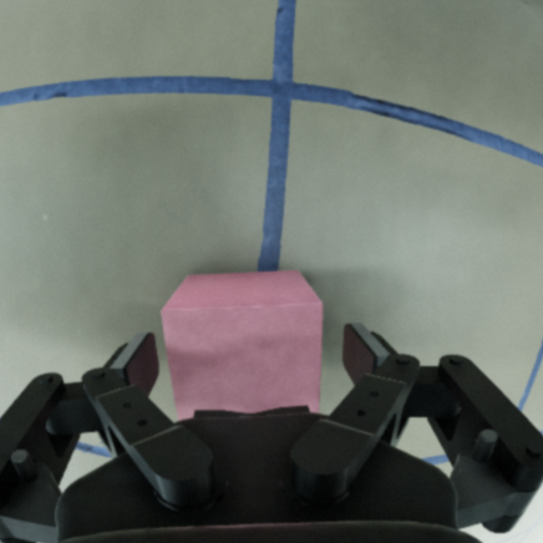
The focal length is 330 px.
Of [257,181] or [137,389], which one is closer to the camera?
[137,389]

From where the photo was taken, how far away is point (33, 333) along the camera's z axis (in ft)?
0.558

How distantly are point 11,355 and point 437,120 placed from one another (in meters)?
0.313

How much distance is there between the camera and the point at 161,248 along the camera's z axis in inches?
6.53

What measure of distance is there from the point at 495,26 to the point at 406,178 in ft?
0.488

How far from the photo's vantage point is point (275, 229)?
0.553 feet

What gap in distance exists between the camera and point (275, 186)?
16.4 centimetres

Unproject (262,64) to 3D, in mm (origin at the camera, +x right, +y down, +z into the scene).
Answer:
(-4, -109, 149)

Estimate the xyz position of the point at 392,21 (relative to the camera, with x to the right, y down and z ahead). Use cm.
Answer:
(7.5, -14.7, 14.7)

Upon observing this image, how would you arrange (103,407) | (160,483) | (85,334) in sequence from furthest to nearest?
1. (85,334)
2. (103,407)
3. (160,483)

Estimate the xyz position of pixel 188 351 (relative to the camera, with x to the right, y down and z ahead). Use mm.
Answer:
(-31, 30, 117)

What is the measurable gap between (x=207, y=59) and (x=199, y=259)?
0.356 ft

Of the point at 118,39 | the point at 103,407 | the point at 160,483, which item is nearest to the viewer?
the point at 160,483

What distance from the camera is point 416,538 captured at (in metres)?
0.022

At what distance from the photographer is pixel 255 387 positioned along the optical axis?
0.122m

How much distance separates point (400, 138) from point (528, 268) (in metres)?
0.137

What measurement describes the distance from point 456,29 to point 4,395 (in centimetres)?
41.0

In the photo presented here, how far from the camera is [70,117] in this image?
0.478 feet

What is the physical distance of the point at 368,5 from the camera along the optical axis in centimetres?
14.4

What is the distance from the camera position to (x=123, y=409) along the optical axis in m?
0.070

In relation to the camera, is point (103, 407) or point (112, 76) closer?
point (103, 407)

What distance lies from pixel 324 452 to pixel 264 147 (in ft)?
0.470

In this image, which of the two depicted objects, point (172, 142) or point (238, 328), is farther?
point (172, 142)
